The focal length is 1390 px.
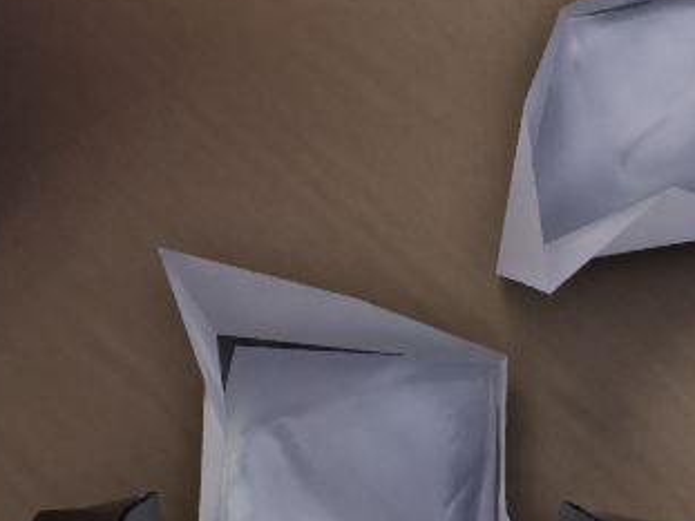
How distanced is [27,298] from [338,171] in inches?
2.45

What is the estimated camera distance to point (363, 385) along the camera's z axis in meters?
0.237

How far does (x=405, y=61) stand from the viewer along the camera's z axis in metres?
0.262

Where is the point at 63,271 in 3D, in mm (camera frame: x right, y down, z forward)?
(-53, 2, 256)

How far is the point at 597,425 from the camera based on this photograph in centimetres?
25.3

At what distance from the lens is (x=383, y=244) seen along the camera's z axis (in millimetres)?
257

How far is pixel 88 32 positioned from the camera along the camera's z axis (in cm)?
26.2

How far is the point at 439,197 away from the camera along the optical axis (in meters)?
0.259

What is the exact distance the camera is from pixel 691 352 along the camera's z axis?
0.255 meters

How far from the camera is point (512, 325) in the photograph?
0.256 meters

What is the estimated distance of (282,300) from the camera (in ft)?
0.747

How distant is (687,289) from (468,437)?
0.051 meters

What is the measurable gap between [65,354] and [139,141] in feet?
0.137

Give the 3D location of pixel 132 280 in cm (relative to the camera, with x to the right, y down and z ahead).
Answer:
(-4.0, 0.4, 25.6)

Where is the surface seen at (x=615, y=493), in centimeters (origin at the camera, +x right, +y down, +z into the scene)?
(4.8, 4.2, 25.2)

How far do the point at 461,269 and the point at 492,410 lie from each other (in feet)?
0.091
